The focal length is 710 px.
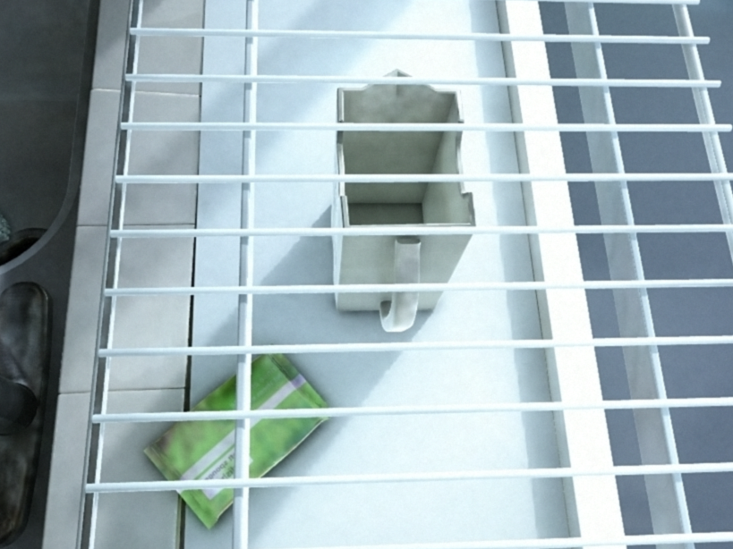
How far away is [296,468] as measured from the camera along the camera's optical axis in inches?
22.88

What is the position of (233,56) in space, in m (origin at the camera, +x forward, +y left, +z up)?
(0.722, 0.135, 0.221)

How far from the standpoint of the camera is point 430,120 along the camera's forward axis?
54.4 centimetres

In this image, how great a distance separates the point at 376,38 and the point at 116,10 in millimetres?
504

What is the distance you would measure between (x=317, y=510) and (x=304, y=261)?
0.216 meters

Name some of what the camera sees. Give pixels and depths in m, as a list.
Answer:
- silver faucet (10, 351): 0.675 m

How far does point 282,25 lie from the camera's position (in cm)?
74.0

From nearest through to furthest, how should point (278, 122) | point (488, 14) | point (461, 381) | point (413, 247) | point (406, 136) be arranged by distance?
point (413, 247), point (406, 136), point (461, 381), point (278, 122), point (488, 14)

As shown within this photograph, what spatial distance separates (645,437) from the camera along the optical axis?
11.69 inches

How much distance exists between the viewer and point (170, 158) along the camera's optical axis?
2.226 ft

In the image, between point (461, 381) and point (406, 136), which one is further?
point (461, 381)

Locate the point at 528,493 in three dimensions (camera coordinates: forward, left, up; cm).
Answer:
(58.6, -13.4, -18.1)

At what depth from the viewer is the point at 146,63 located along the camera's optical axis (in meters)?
0.716

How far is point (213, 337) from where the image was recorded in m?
0.616

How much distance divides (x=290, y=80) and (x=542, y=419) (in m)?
0.401

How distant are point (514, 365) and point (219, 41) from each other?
1.428 feet

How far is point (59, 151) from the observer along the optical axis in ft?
3.438

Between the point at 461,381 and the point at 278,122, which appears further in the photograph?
the point at 278,122
